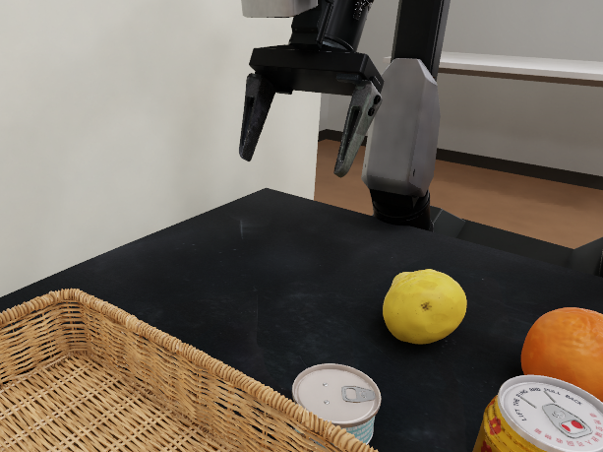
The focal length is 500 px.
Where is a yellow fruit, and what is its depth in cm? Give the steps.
Pixel: (418, 316)
Opposite edges: (382, 306), (466, 306)
Span in pixels = 466 - 382 = 84 px
True span: about 6.9 cm
Depth = focal length * true span / span in pixels = 500 * 6.9 / 84 = 41.1 cm
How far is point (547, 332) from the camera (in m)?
0.370
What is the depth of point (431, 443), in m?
0.350
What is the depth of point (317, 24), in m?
0.383
